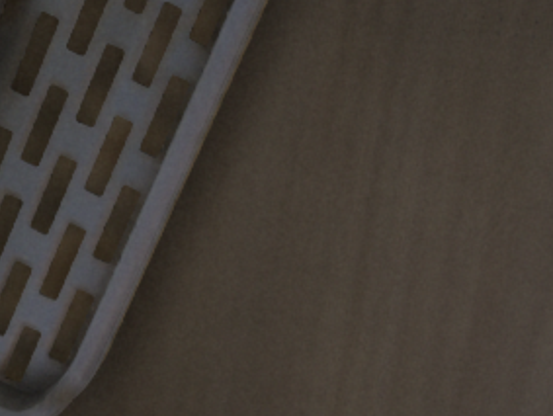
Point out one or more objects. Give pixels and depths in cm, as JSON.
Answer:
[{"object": "small white towel rack", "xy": [79, 209], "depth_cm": 34.6}]

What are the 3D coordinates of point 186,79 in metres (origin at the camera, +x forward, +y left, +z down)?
(0.336, 0.023, -0.033)

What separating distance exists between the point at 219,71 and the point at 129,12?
0.027m

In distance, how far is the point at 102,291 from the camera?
0.351 meters

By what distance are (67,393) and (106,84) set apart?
0.272 ft

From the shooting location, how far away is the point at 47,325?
35.5 cm

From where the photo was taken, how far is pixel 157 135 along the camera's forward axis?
0.351 meters

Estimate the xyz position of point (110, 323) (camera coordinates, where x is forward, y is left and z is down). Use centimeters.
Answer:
(34.9, 4.4, 3.1)

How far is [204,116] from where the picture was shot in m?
0.334

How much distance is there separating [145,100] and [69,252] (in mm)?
51

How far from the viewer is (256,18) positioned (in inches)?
13.05

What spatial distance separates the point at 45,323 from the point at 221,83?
0.270 ft

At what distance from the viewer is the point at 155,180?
1.113ft

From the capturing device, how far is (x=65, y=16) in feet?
1.099

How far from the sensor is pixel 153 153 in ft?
1.154
